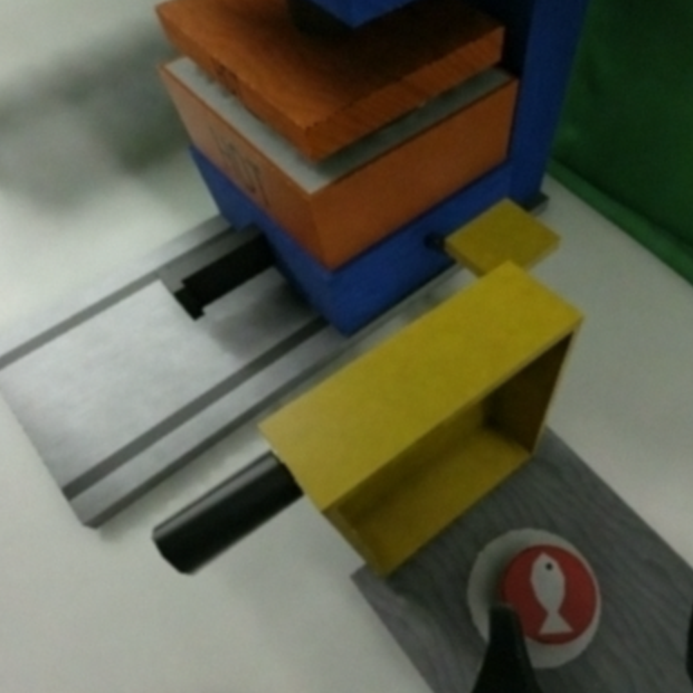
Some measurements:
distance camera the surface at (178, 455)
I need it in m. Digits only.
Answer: 0.256
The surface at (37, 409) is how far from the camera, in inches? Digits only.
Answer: 11.5
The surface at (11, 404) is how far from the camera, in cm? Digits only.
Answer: 29.7
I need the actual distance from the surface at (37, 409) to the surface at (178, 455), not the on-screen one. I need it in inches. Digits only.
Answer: 3.6
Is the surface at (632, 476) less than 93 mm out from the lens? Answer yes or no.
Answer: no
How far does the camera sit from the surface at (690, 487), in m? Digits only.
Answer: 0.193
